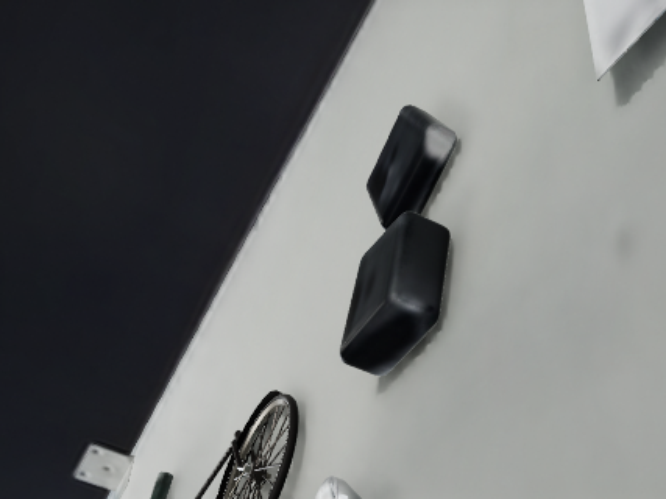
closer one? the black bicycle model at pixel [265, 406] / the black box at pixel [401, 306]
I'd say the black box.
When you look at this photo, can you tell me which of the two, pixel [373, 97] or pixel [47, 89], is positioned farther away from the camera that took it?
Pixel [47, 89] is the farther one.
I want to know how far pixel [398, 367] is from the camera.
Maybe 24.5 centimeters.
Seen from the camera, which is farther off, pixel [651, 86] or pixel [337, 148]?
pixel [337, 148]
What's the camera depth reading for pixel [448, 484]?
About 19.1 centimeters.
